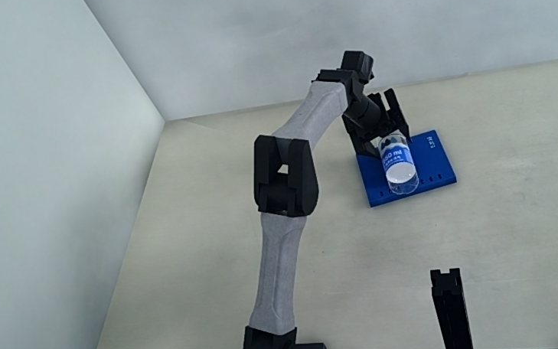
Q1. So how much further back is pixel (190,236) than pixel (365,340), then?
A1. Close to 0.29 meters.

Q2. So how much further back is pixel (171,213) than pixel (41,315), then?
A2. Close to 0.32 meters.

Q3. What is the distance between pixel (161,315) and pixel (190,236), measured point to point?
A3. ~0.20 meters

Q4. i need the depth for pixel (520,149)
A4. It's 1.24 meters away.

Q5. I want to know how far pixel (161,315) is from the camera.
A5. Maybe 1.27 meters.

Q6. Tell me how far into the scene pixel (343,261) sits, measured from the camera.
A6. The depth is 1.21 meters.

